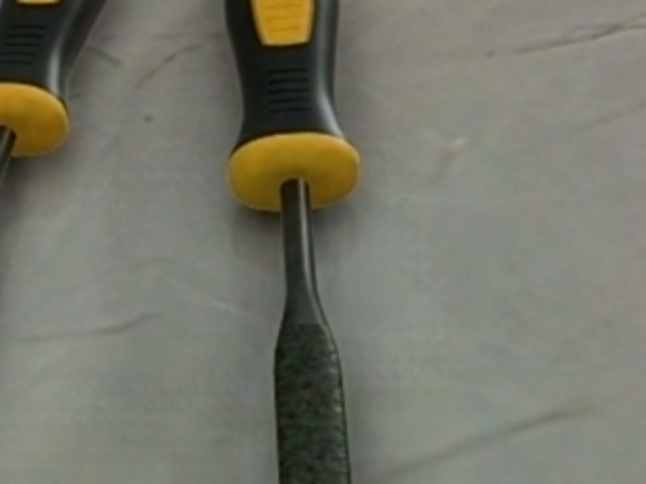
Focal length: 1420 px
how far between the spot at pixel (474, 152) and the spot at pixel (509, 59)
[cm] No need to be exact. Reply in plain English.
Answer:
distance from the spot at pixel (474, 152) to the spot at pixel (509, 59) is roughly 2 centimeters
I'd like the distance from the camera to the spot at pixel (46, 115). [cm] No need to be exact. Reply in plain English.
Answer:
The scene depth at the spot at pixel (46, 115) is 19 centimeters.
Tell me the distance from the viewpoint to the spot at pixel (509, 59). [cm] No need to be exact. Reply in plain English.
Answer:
The distance from the camera to the spot at pixel (509, 59) is 21 centimeters.
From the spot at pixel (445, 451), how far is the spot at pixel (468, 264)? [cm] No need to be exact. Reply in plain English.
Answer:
The actual distance between the spot at pixel (445, 451) and the spot at pixel (468, 264) is close to 3 centimeters.
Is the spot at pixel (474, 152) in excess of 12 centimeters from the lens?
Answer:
Yes.
